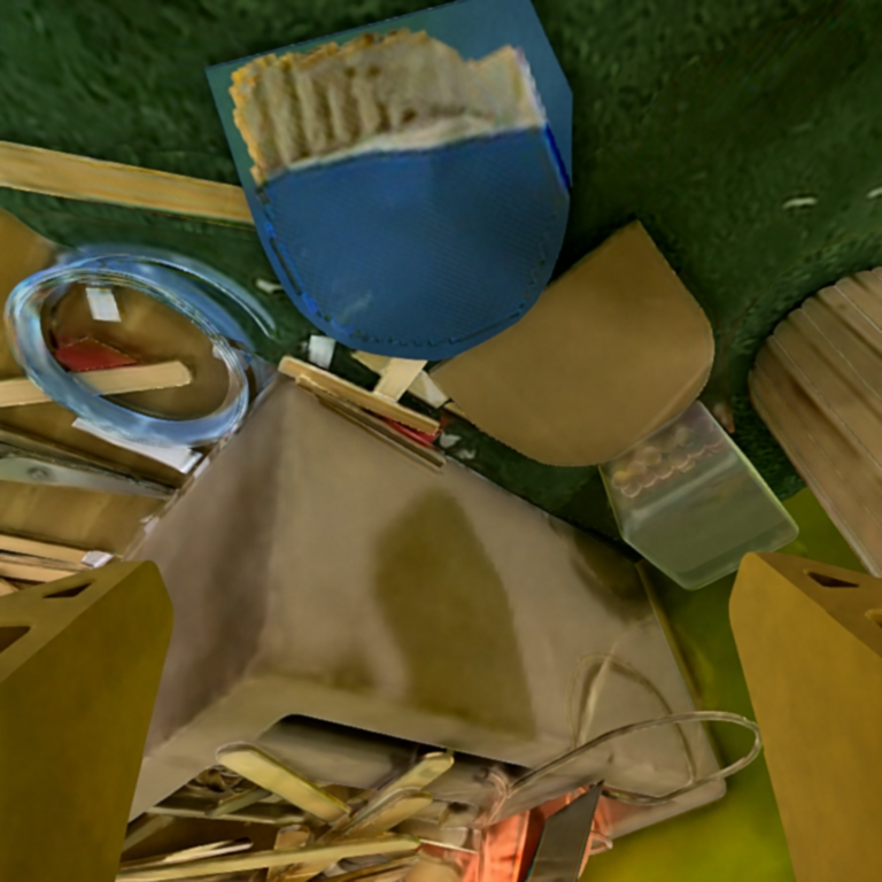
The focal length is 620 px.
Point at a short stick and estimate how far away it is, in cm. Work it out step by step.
Position in the image: (339, 388)
Opposite edges: (280, 361), (437, 429)
Span in pixels = √((437 - 280)² + (429 - 361)²) = 171 px
Physical span ≈ 5.1 cm
Distance from the camera = focal length × physical span / span in pixels = 620 × 5.1 / 171 = 18.5 cm
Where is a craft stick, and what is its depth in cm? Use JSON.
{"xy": [28, 161], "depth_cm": 13.5}
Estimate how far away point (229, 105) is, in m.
0.131
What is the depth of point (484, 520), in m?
0.211
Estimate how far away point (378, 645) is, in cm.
14.2
